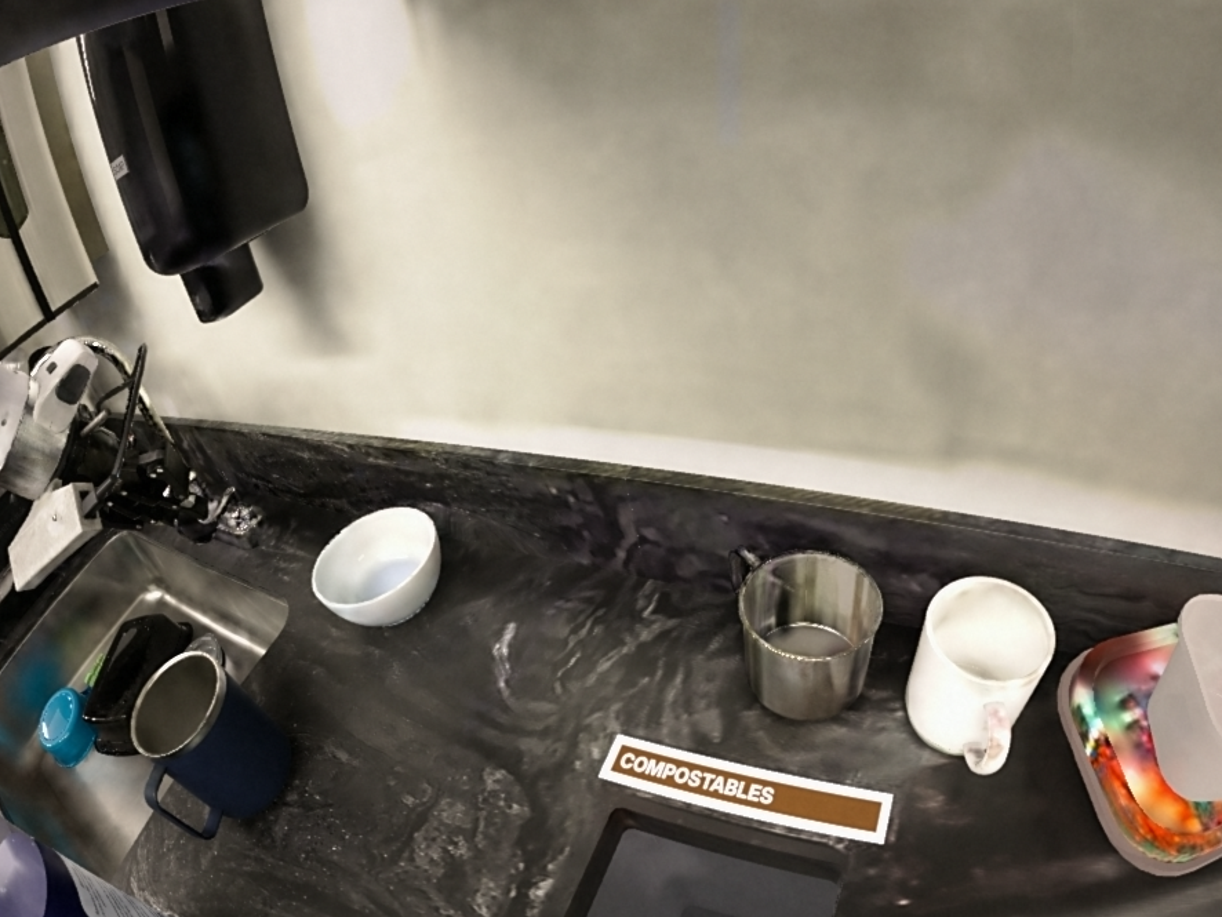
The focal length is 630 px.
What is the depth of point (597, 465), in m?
0.451
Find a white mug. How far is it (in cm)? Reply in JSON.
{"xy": [977, 618], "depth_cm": 37.2}
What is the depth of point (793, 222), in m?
0.292
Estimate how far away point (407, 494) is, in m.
0.545
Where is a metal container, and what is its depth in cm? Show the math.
Location: (784, 611)
Endpoints: (805, 549), (805, 720)
Apparent span = 720 - 549 = 171 px
Actual span ~ 11.1 cm
Distance = focal length * actual span / apparent span = 630 * 11.1 / 171 = 40.9 cm
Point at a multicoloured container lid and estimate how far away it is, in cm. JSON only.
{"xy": [1134, 792], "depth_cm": 27.2}
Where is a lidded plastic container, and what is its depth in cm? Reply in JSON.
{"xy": [1137, 861], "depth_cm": 25.0}
